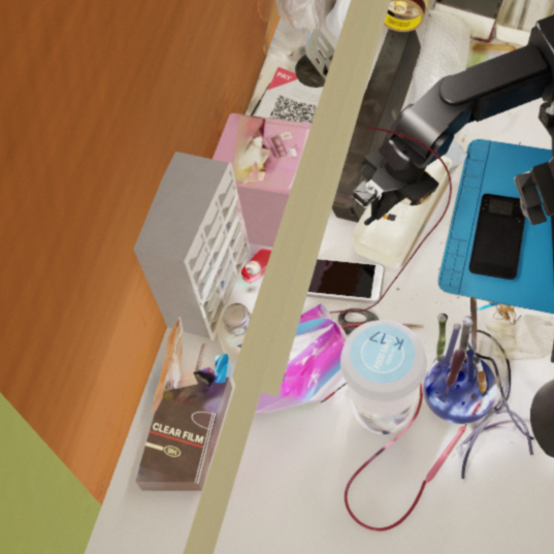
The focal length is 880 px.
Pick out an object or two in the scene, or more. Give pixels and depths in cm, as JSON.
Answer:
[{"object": "dark box", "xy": [190, 414], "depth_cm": 124.4}]

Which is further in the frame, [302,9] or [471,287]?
[302,9]

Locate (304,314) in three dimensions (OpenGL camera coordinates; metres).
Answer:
(0.041, -0.054, -1.296)

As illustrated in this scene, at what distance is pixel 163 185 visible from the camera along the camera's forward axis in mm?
1228

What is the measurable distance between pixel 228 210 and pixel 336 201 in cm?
20.1

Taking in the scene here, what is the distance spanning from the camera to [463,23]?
5.213ft

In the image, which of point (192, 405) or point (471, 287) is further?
point (471, 287)

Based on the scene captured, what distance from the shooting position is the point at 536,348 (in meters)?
1.289

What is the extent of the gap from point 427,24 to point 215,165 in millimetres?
565

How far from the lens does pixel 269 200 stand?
1.313 meters

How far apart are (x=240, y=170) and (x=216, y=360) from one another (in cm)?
28.0

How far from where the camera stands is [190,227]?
118.7cm

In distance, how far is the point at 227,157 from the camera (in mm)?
1319

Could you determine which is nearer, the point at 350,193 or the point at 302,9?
the point at 350,193

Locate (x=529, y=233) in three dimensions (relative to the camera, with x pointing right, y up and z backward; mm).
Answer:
(395, 68, -1389)

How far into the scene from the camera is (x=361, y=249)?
137.8 cm

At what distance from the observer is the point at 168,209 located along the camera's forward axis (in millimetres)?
1205

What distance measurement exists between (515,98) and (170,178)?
49.3 centimetres
